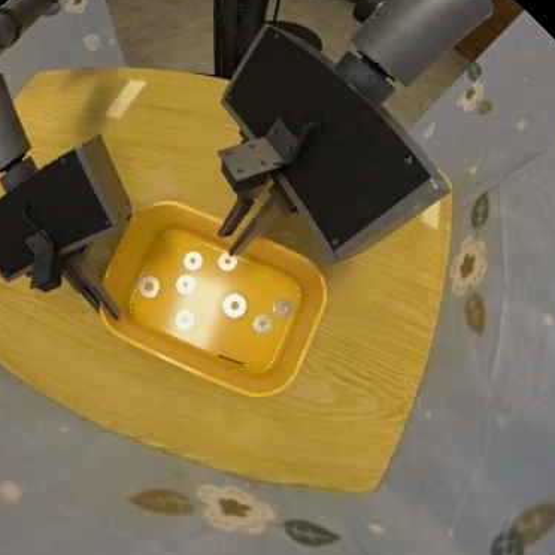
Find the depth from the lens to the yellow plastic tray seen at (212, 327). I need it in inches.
13.0 in, roughly.

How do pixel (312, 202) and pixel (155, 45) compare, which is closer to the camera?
Pixel (312, 202), I think.

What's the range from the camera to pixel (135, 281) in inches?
12.5 in from the camera.

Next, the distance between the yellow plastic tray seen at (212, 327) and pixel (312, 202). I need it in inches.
roughly 9.0 in

